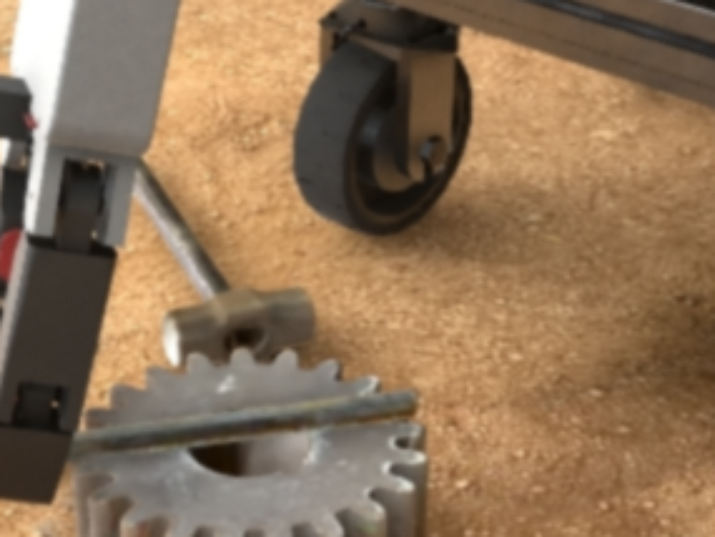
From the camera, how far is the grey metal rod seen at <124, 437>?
approx. 0.91 m
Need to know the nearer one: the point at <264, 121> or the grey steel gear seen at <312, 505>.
the grey steel gear seen at <312, 505>
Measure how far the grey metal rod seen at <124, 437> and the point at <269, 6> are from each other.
approx. 0.79 m
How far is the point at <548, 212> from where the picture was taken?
approx. 1.31 m
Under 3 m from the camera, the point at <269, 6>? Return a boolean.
true
